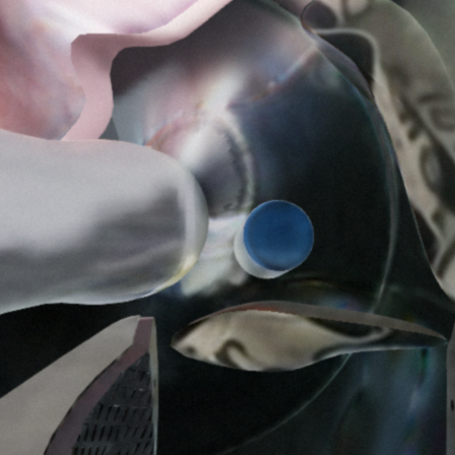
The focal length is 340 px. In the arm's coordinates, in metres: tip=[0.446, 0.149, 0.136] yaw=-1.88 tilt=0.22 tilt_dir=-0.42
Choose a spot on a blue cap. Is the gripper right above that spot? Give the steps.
Blue cap: at (276, 228)
Going straight down, the gripper lands at: (277, 268)
Offset right in the picture: about 0.001 m
Offset up in the picture: about 0.021 m
Picture right, in the arm's axes = (cos(yaw), sin(yaw)) = (cos(-1.88), sin(-1.88)) = (-0.304, -0.953)
Picture up, in the arm's axes = (-sin(yaw), cos(yaw)) = (0.953, -0.304)
Move = offset right * picture right + offset up * picture up = 0.001 * (-0.304, -0.953) + 0.021 * (0.953, -0.304) = (0.020, -0.007) m
New position = tip + move = (0.446, 0.149) + (0.020, -0.007) = (0.466, 0.142) m
Length of the move = sqrt(0.020^2 + (-0.007)^2) = 0.021 m
Lined up (within 0.02 m)? 0.021 >= 0.02, so no
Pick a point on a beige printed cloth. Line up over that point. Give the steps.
Beige printed cloth: at (384, 53)
Going straight down, the gripper lands at: (277, 268)
Offset right in the picture: about 0.045 m
Offset up in the picture: about 0.097 m
Picture right, in the arm's axes = (cos(yaw), sin(yaw)) = (cos(-1.88), sin(-1.88)) = (-0.304, -0.953)
Picture up, in the arm's axes = (-sin(yaw), cos(yaw)) = (0.953, -0.304)
Move = offset right * picture right + offset up * picture up = 0.045 * (-0.304, -0.953) + 0.097 * (0.953, -0.304) = (0.079, -0.072) m
New position = tip + move = (0.446, 0.149) + (0.079, -0.072) = (0.525, 0.077) m
Length of the move = sqrt(0.079^2 + (-0.072)^2) = 0.107 m
Lined up before moving (within 0.02 m)? 0.107 >= 0.02, so no
